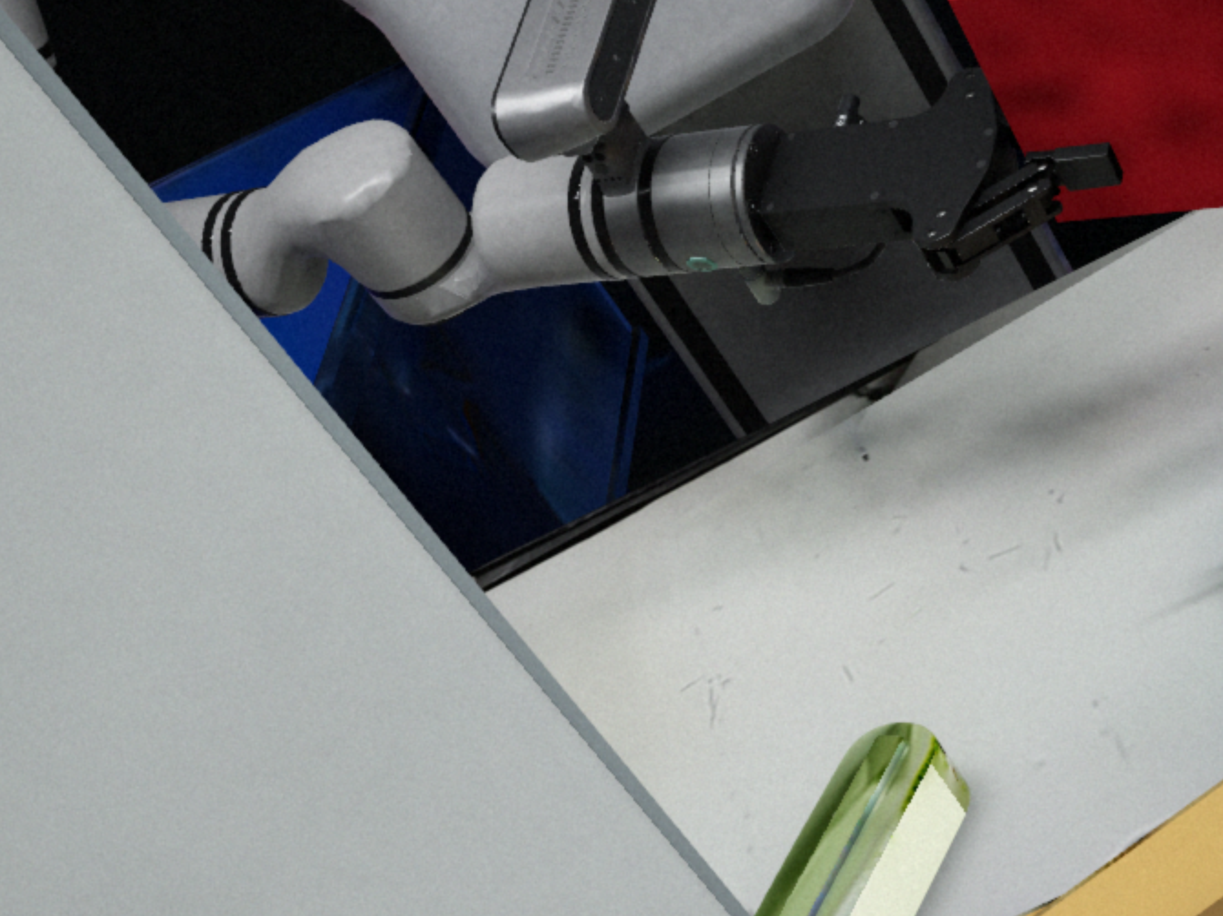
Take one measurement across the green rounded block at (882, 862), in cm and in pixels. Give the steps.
Physical size ≈ 5.2 cm
Edge pixels: (807, 821), (928, 888)
Size in the image = √((928 − 807)² + (888 − 821)²) = 138 px
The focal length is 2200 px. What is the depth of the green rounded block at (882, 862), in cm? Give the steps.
Depth = focal length × physical size / size in the image = 2200 × 5.2 / 138 = 82.9 cm
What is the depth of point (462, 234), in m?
0.957
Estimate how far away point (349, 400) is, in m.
1.364
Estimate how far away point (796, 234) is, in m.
0.870
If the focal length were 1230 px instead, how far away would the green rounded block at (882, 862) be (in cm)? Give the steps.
Depth = focal length × physical size / size in the image = 1230 × 5.2 / 138 = 46.3 cm
